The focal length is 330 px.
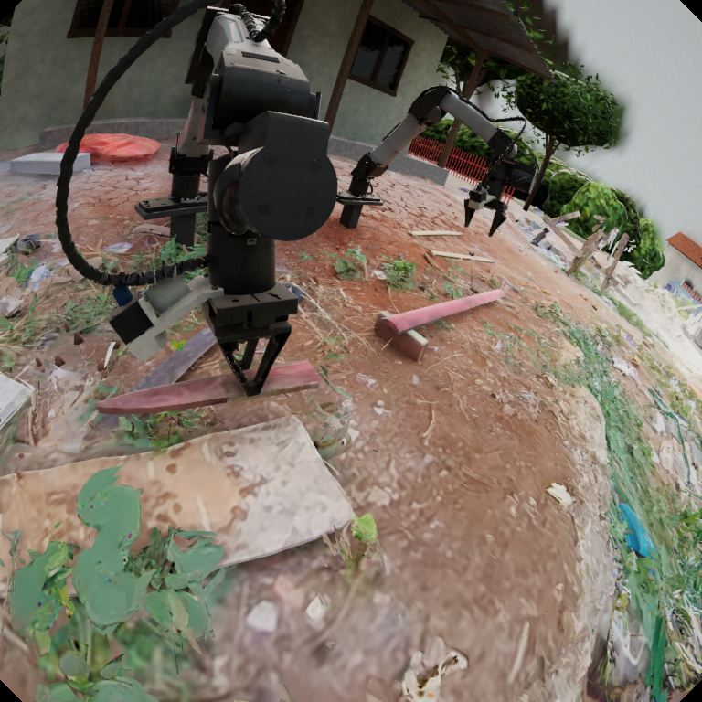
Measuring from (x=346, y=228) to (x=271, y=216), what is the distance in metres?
0.968

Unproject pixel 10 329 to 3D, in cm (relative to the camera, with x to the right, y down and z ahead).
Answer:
(-62.0, -3.9, 37.3)

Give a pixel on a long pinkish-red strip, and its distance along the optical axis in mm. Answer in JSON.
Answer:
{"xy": [420, 321], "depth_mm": 597}

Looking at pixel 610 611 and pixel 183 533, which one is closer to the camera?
pixel 183 533

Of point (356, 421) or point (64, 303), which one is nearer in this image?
point (356, 421)

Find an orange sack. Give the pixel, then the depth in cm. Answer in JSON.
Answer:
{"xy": [132, 146], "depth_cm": 120.5}

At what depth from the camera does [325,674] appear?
0.521ft

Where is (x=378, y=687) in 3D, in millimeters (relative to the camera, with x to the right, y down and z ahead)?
(20, 242, 149)

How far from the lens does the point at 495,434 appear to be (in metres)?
0.429

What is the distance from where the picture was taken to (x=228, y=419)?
0.368 meters

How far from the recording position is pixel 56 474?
8.69 inches

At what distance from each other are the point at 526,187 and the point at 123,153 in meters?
1.744

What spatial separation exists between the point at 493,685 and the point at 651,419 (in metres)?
1.420

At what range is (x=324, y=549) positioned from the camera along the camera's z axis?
25.7cm

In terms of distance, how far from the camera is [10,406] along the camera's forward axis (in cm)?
26.9

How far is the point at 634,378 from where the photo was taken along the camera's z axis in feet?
4.032

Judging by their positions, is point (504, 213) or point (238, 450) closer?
point (238, 450)

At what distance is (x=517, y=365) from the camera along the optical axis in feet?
2.265

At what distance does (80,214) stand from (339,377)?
105.2 cm

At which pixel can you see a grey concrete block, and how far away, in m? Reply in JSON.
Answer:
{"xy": [46, 160], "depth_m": 0.953}
